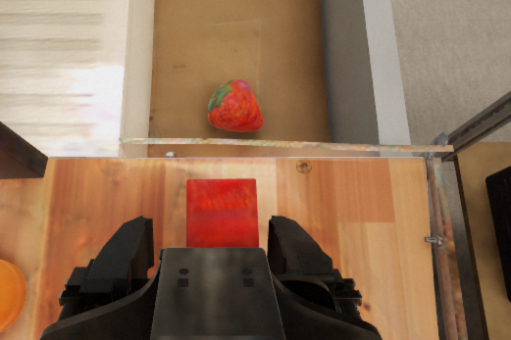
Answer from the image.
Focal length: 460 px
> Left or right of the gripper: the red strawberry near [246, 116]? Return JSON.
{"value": "right"}
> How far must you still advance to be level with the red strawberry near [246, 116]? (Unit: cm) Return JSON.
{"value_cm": 15.7}
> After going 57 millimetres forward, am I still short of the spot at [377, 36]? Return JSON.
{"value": true}
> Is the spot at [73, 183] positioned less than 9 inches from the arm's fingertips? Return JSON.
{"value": true}
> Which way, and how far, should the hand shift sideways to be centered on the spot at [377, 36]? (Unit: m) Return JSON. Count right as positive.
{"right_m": 0.108}
